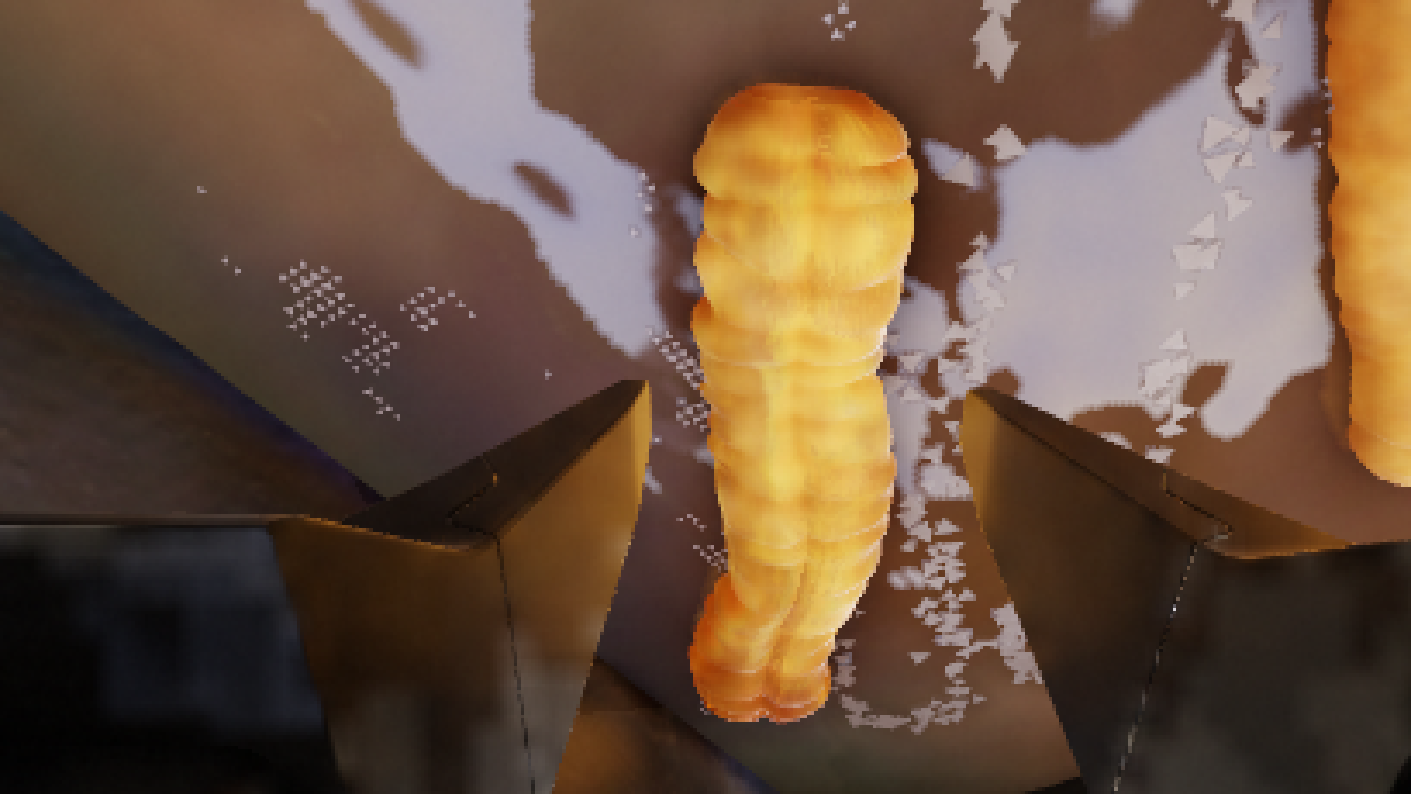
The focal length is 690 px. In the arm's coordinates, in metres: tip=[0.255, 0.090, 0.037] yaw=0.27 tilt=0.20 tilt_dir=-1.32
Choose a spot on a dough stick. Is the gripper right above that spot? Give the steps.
Dough stick: pixel (774, 402)
Going straight down, the gripper lands at: (799, 307)
Offset right in the image ≈ -0.004 m
Offset up in the image ≈ -0.027 m
Image right, in the arm's axes = (cos(yaw), sin(yaw)) = (cos(0.27), sin(0.27)) = (0.964, 0.267)
Image up, in the arm's axes = (-sin(yaw), cos(yaw)) = (-0.267, 0.964)
Move = offset right · image right + offset up · image up = -0.004 · (0.964, 0.267) + (-0.027) · (-0.267, 0.964) = (0.003, -0.027) m
Target = tip + move = (0.255, 0.090) + (0.003, -0.027) = (0.258, 0.063) m
Distance to move = √(0.003² + (-0.027)²) = 0.027 m
Lined up (within 0.02 m)? 0.027 ≥ 0.02, so no
